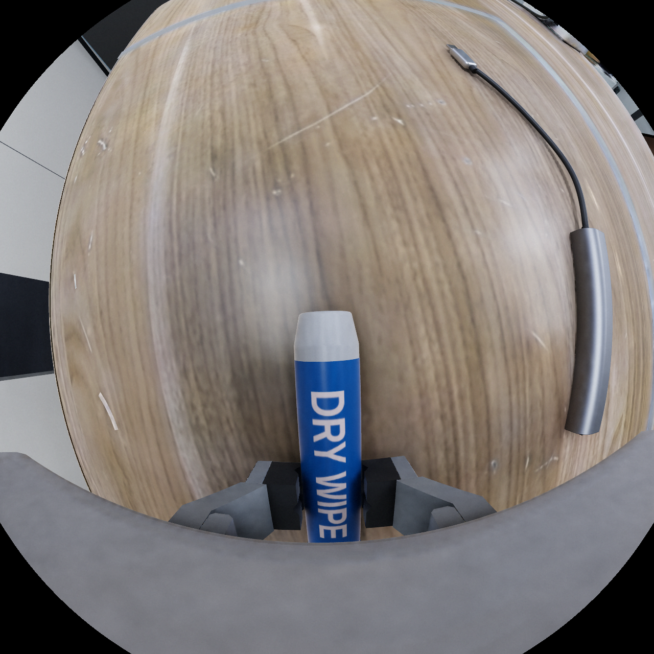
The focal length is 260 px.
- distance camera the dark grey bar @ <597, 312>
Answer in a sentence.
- The dark grey bar @ <597, 312> sits 8.3 centimetres from the camera.
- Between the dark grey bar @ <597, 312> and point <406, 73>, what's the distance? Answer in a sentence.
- Between the dark grey bar @ <597, 312> and point <406, 73>, the distance is 17.2 centimetres.
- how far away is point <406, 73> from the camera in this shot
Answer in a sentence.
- In camera coordinates, point <406, 73> has a depth of 10.1 centimetres.
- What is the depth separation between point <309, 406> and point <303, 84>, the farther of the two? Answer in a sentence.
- Along the optical axis, point <303, 84> lies beyond point <309, 406> by 3.5 centimetres.
